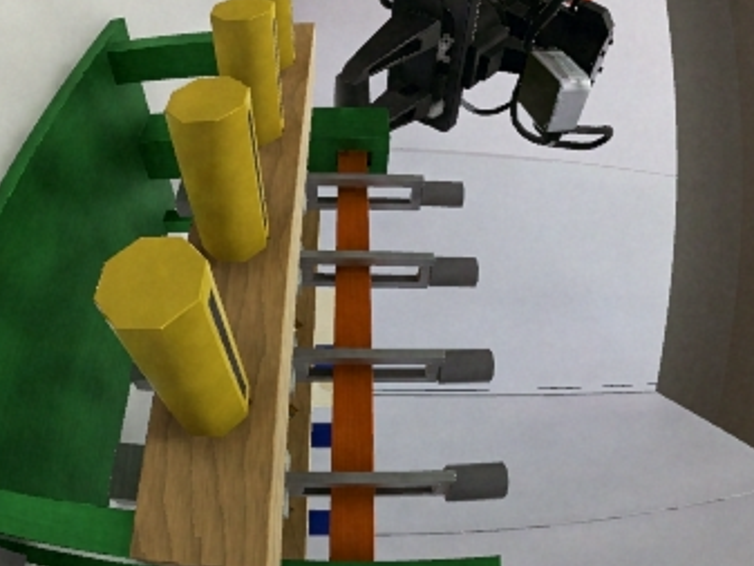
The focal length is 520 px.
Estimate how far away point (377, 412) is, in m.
0.777
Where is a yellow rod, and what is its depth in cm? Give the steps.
Pixel: (200, 361)
Endpoints: (138, 366), (223, 308)
Size in pixels = sqrt((223 - 138)^2 + (366 - 308)^2) = 103 px
True size ≈ 1.6 cm
Depth = focal length * true size / size in pixels = 520 * 1.6 / 103 = 8.1 cm
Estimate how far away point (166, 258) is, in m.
0.070
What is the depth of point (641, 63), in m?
0.755
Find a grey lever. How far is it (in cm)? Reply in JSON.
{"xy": [428, 262], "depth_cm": 20.2}
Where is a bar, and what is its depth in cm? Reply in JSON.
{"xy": [356, 439], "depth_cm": 16.8}
